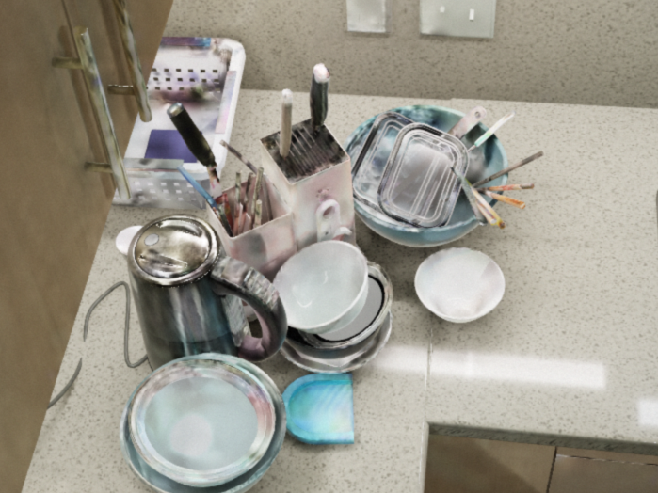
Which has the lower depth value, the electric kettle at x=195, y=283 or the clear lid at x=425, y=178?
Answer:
The electric kettle
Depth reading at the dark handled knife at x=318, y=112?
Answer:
About 1.63 metres
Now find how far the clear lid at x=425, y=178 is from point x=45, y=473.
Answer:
About 0.70 metres
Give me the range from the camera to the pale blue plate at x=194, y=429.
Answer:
About 1.53 metres
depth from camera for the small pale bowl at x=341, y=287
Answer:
About 1.72 metres
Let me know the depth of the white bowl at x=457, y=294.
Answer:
About 1.77 metres
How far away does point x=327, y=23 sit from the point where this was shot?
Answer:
About 1.94 metres
